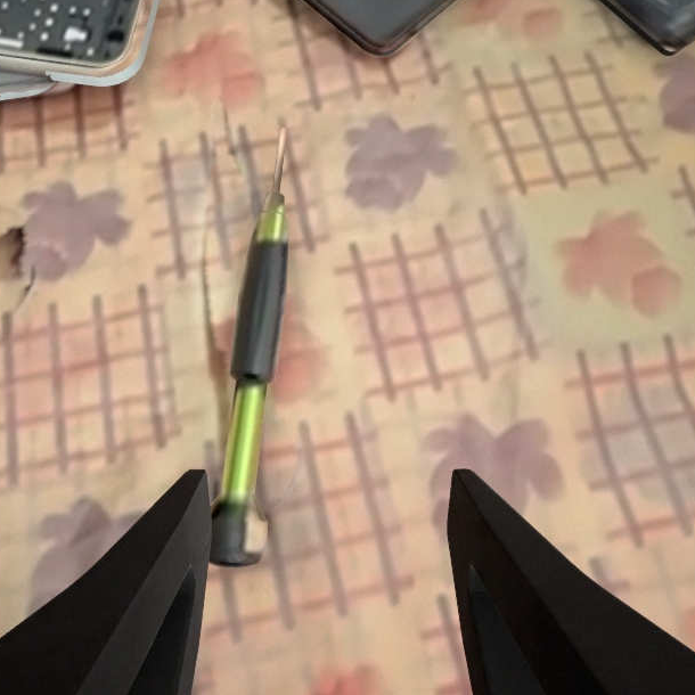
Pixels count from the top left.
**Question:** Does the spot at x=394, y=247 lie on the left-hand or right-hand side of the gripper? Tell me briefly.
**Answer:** Right, as far as I can tell.

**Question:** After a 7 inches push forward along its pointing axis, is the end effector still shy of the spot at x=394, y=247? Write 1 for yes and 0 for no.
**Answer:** 0

